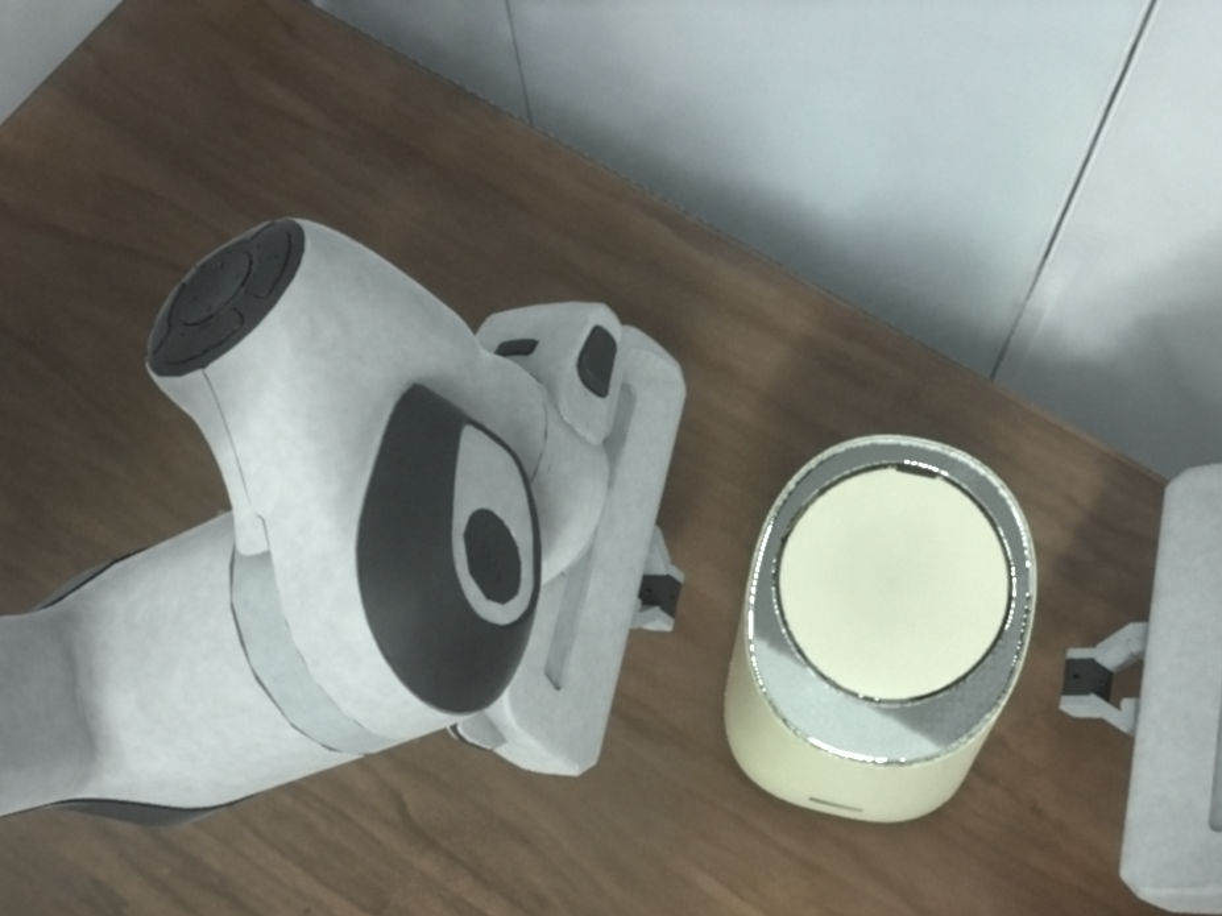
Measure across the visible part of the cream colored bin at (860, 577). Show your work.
Physical span ≈ 12.5 cm
Edges: (745, 598), (1024, 657)
Apparent span = √((1024 − 745)² + (657 − 598)²) = 285 px
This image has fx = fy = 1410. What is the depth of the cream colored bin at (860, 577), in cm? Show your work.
Depth = focal length × physical span / apparent span = 1410 × 12.5 / 285 = 61.8 cm
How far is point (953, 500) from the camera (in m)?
0.629
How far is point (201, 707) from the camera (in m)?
0.454
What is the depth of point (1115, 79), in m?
0.699
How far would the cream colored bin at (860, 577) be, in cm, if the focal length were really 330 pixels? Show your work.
Depth = focal length × physical span / apparent span = 330 × 12.5 / 285 = 14.5 cm
